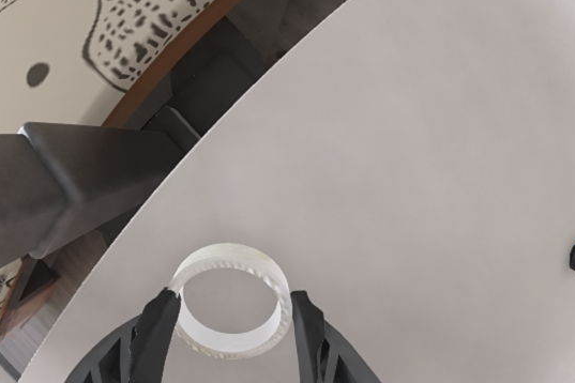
Input: right of the claw: the yellow box cutter? Reply YES or NO.
Output: YES.
Input: What forward distance along the gripper's pointing direction separates the fingertips from the yellow box cutter? Use a full sentence.
Output: Along where the gripper points, the separation between its tips and the yellow box cutter is 2.3 centimeters.
